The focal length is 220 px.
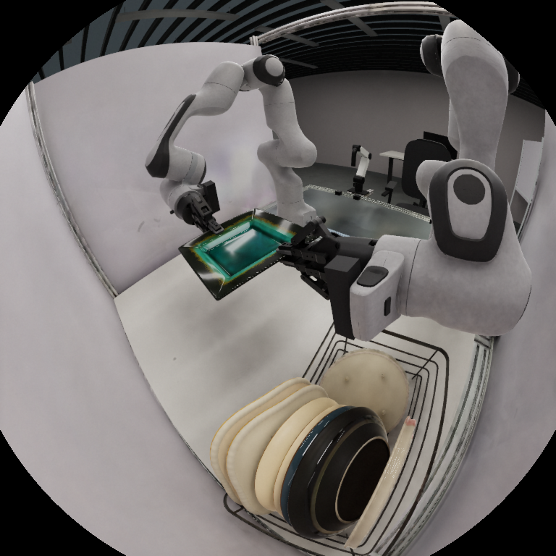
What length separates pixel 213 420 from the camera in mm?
381

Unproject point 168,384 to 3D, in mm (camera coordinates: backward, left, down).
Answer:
(-448, 271, 262)

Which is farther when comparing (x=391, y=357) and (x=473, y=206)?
(x=391, y=357)

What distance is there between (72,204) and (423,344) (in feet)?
3.529

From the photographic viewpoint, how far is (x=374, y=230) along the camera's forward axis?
0.871m

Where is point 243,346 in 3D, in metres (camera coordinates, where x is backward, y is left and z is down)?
(-0.524, 0.086, 0.171)

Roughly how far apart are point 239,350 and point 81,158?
2.700ft

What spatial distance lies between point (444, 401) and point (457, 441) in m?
0.188

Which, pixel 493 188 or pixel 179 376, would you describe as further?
pixel 179 376

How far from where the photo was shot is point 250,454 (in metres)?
0.192

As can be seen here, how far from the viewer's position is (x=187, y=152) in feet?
1.621

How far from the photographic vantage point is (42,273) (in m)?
0.211

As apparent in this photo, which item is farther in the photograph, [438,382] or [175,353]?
[175,353]

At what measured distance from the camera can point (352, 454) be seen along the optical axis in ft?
0.621

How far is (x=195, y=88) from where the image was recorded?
61.2 cm

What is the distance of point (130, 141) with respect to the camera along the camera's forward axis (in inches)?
21.85

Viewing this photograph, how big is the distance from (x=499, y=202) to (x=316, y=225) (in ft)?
0.698
